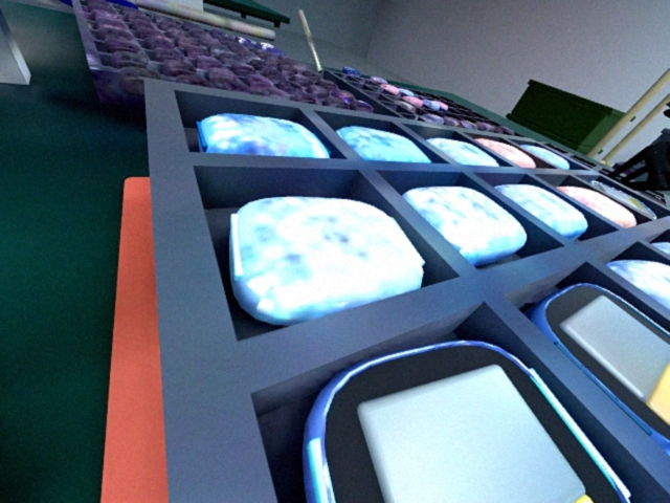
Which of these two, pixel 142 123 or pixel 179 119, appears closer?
pixel 179 119

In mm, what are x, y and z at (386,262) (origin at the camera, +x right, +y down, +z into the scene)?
(14, 3, 69)

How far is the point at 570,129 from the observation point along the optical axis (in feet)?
5.820

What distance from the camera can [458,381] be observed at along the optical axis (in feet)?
0.172

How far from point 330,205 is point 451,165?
10.1cm

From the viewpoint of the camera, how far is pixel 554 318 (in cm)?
7.8

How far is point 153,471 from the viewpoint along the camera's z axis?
88mm

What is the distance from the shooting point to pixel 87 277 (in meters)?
0.146

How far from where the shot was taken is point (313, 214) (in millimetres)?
76

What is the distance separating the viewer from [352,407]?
4.5 centimetres

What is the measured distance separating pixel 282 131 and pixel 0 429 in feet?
0.523

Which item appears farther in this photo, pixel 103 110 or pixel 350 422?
pixel 103 110

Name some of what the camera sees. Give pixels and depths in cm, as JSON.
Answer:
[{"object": "long beige bar", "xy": [621, 123], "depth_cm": 94.8}]

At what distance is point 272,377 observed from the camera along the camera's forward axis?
4.2cm

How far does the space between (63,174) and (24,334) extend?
14.3 centimetres

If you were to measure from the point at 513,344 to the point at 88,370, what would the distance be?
0.168 m

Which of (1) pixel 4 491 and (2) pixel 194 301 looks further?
(1) pixel 4 491

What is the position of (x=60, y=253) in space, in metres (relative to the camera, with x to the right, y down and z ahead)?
(-0.164, 0.001, 0.153)
